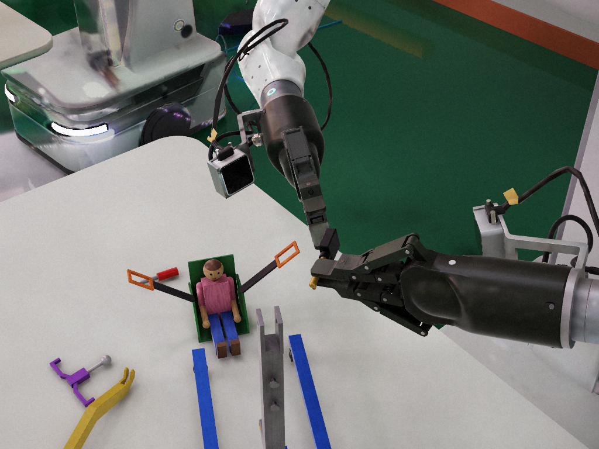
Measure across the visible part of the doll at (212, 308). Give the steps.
Actual size ≈ 4.9 cm
Edges: (200, 311), (236, 304)
Size in pixels = √((236 − 200)² + (311 − 304)²) = 37 px
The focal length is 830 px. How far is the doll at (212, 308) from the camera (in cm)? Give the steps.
Depth = focal length × actual size / size in pixels = 830 × 4.9 / 37 = 109.9 cm
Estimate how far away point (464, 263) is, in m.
0.744
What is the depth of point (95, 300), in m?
1.166
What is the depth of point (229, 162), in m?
0.984
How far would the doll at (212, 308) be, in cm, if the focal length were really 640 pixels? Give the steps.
Depth = focal length × actual size / size in pixels = 640 × 4.9 / 37 = 84.8 cm
